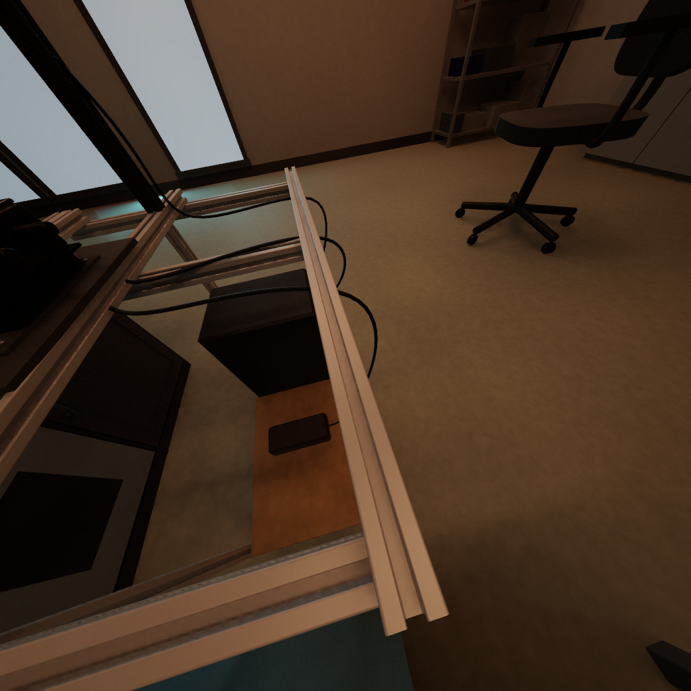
Prompt: Is pixel (407, 274) farther from the camera than pixel (397, 506), or is it the other way around?
Response: pixel (407, 274)

Prompt: How far is pixel (279, 358) from me, looking through this camera?
Response: 462 millimetres

Prompt: Say the depth of pixel (476, 514).
Response: 516 millimetres

Prompt: How far is pixel (448, 418) from pixel (476, 514)?
Response: 237 millimetres

Prompt: distance from camera to pixel (104, 121)?
Response: 243 millimetres

Prompt: What is the distance between the camera and pixel (270, 382)?
Response: 527 millimetres

Prompt: Give me the direct distance from pixel (270, 382) to pixel (397, 506).
Response: 499 millimetres

Prompt: Tell me how far it is between pixel (279, 358) and pixel (407, 274).
Response: 915 millimetres

